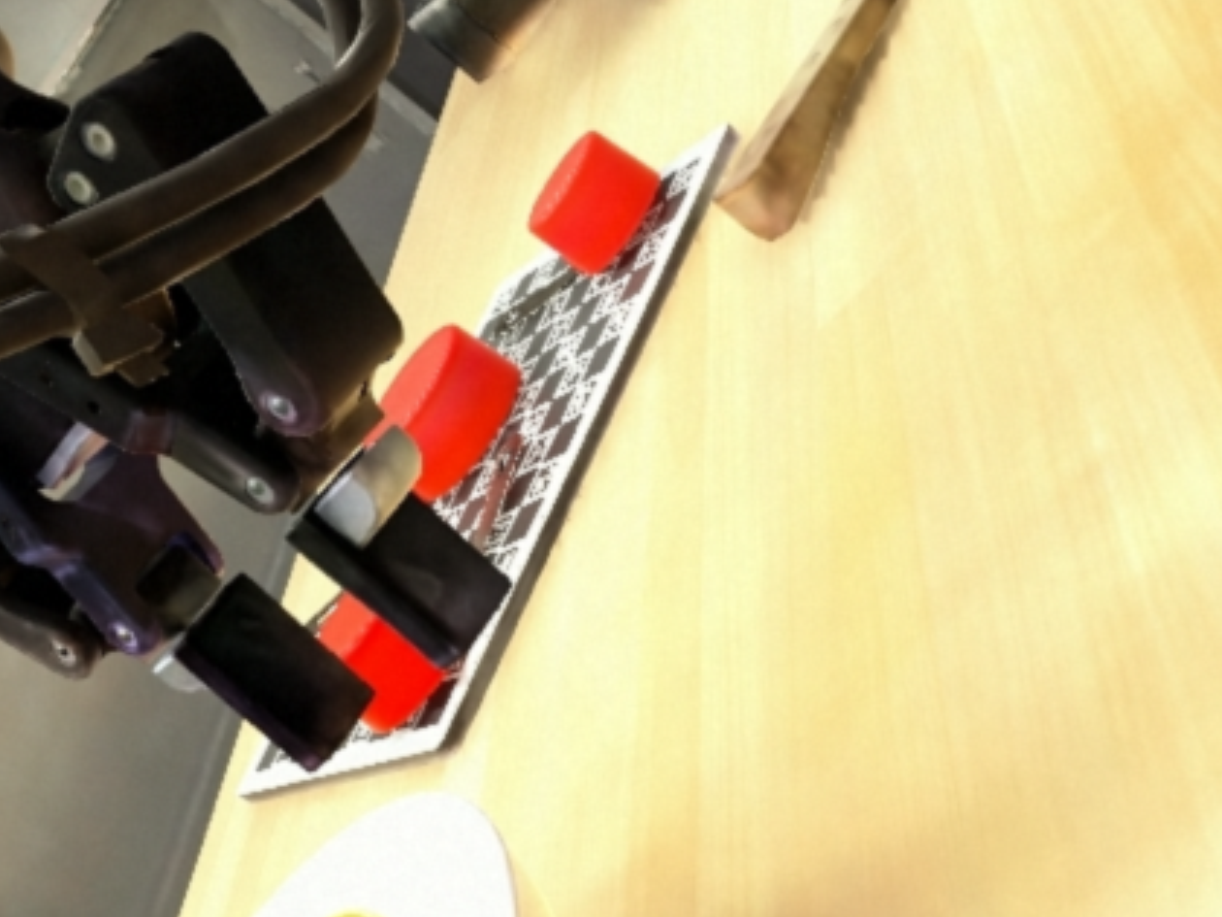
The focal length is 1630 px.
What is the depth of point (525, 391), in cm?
70.2
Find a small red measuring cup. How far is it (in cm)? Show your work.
Location: (606, 196)
Edges: (526, 222), (601, 272)
Apparent size = √((601 − 526)² + (272 − 222)²) = 90 px
Actual size ≈ 3.8 cm
Distance = focal length × actual size / apparent size = 1630 × 3.8 / 90 = 68.8 cm
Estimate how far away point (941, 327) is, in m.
0.444
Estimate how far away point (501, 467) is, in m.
0.649
